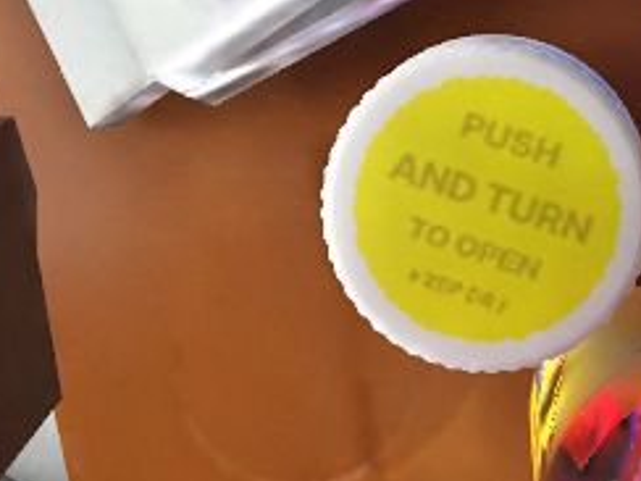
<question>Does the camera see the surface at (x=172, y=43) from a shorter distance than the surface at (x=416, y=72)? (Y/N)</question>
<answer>N</answer>
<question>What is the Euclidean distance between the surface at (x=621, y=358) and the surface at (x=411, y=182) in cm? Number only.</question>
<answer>3.7</answer>
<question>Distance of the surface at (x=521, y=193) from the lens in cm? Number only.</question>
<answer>12.1</answer>
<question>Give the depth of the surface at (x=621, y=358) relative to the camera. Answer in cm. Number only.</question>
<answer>13.5</answer>
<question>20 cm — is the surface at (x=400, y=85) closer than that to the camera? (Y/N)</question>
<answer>Y</answer>
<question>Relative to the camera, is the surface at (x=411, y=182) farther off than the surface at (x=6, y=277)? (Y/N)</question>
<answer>Y</answer>
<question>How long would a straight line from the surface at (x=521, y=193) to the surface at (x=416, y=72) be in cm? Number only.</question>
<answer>1.8</answer>
